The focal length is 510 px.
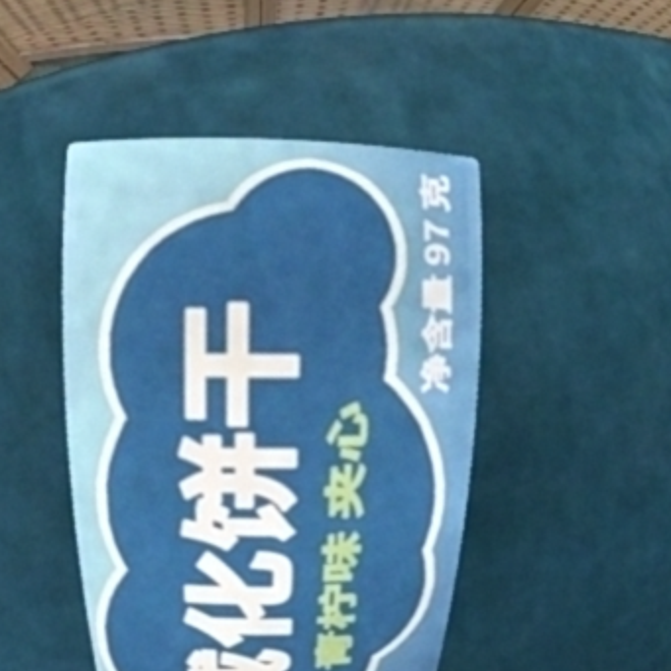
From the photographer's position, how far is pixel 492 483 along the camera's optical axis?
169 mm

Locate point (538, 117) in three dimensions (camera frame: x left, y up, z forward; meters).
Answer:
(-0.077, 0.080, 0.168)

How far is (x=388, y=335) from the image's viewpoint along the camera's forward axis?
0.064 m

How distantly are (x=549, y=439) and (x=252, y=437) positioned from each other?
0.143 metres

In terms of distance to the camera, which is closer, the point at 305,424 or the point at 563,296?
the point at 305,424

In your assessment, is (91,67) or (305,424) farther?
(91,67)

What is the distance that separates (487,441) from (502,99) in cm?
12.0

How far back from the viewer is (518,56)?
0.167 metres

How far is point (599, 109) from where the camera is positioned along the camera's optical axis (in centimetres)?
17.3

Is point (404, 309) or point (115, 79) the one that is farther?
point (115, 79)

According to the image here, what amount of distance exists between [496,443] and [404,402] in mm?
117

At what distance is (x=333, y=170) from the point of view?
63 mm

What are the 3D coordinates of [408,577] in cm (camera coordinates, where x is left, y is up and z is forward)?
(-1.1, -3.3, 6.6)

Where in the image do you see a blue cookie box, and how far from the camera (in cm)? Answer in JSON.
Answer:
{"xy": [284, 266], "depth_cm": 6.2}

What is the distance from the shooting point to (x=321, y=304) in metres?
0.063

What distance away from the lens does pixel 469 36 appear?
164 millimetres

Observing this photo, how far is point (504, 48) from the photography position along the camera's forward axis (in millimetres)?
166

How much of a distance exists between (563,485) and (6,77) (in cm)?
105.9
